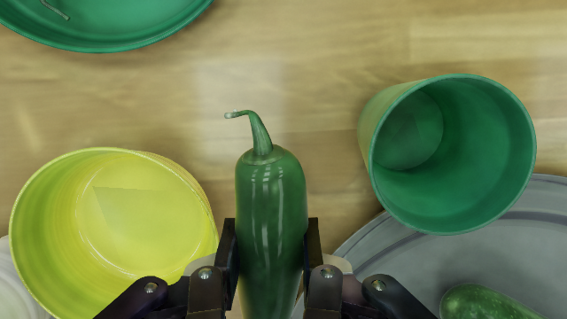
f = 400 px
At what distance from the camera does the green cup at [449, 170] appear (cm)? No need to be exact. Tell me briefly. 23cm.
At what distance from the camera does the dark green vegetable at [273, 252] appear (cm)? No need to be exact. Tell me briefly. 17cm.
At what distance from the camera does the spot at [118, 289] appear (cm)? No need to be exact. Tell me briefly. 27cm.
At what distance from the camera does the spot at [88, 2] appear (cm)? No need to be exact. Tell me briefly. 24cm.
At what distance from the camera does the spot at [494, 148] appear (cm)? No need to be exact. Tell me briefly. 20cm.
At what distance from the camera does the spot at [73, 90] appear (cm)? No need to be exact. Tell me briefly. 26cm.
